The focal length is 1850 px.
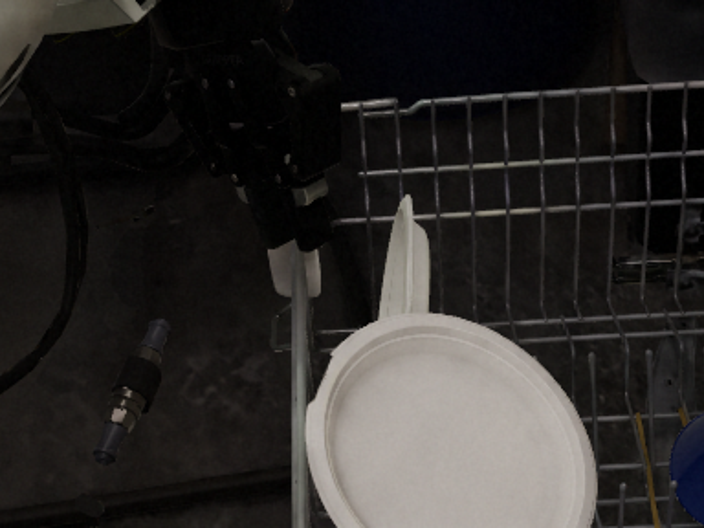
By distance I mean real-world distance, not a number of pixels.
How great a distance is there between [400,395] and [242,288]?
1.15m

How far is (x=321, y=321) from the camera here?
2.15 m

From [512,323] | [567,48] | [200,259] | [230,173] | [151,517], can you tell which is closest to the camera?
[230,173]

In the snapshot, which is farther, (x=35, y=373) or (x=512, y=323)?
(x=35, y=373)

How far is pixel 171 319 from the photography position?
216.6 cm

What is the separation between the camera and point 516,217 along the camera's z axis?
7.495 feet

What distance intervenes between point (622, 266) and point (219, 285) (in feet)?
3.13

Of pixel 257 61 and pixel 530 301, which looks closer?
pixel 257 61

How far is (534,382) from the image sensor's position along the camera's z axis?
42.63 inches

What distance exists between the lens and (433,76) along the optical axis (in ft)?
7.78

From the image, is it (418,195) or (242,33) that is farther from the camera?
(418,195)

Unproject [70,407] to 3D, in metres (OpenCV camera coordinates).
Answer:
(-0.315, 0.161, 2.063)

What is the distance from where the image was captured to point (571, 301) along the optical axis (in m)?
2.17

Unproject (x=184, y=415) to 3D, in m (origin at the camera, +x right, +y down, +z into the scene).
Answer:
(-0.186, 0.168, 2.049)

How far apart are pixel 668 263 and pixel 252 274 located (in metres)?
0.96

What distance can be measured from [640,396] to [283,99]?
46.44 inches

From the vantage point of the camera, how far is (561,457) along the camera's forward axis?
107.0 cm

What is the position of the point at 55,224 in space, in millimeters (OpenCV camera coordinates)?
(-370, -49, 2303)

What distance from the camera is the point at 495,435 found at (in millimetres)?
1070

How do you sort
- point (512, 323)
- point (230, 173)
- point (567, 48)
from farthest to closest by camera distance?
point (567, 48), point (512, 323), point (230, 173)

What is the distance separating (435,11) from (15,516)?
82.7 centimetres

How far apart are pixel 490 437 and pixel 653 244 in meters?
1.18

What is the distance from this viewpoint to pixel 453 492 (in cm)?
104.0
